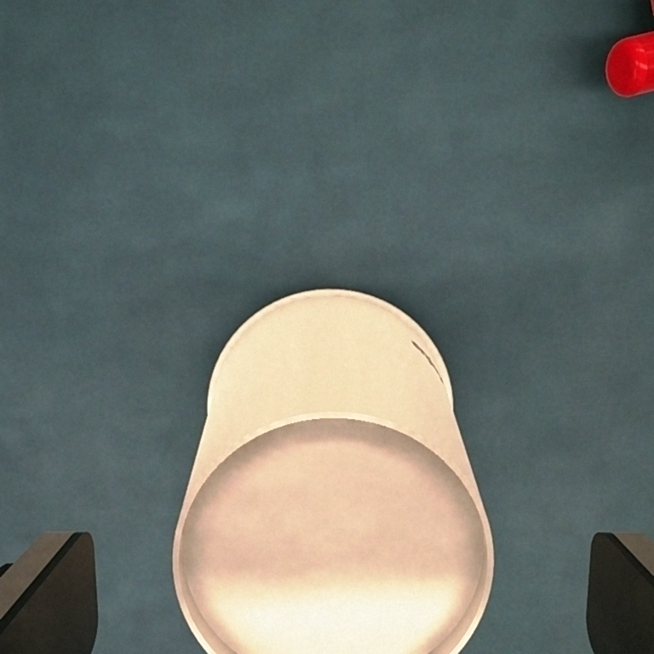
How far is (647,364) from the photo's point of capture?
0.19 m

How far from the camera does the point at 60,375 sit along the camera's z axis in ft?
0.61

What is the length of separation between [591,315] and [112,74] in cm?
15.5

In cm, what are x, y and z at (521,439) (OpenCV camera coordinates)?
(6.0, 3.5, 19.1)

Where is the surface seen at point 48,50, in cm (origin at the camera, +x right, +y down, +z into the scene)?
(-7.8, -7.7, 17.2)

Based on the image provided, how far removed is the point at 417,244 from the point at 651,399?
0.284 ft

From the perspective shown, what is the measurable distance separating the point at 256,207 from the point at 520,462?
112mm

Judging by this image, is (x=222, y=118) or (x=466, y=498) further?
(x=222, y=118)

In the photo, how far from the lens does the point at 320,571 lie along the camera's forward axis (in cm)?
10.8

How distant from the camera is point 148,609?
0.20 metres

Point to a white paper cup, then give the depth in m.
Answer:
(333, 454), 0.104 m

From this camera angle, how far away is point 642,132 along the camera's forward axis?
0.576 feet

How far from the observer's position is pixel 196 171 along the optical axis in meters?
0.18

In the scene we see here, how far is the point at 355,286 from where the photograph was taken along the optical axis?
7.20 inches

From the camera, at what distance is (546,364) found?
7.35 inches

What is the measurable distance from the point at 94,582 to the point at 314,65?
14.0 cm

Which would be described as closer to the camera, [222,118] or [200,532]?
[200,532]

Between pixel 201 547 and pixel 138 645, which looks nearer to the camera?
pixel 201 547
